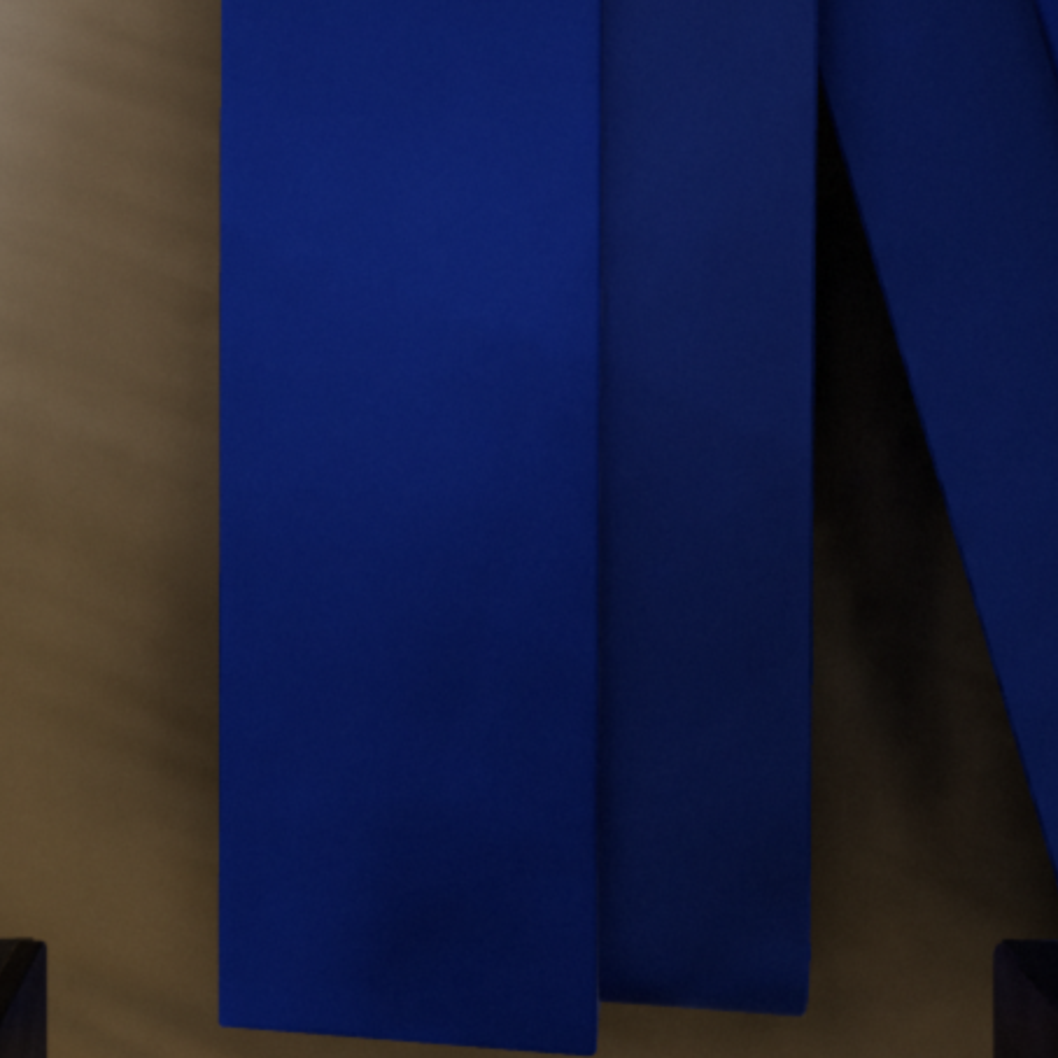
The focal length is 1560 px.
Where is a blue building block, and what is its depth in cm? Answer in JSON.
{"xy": [537, 551], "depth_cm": 15.2}
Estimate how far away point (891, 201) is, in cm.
15.1
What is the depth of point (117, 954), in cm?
19.3
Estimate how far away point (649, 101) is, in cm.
15.1
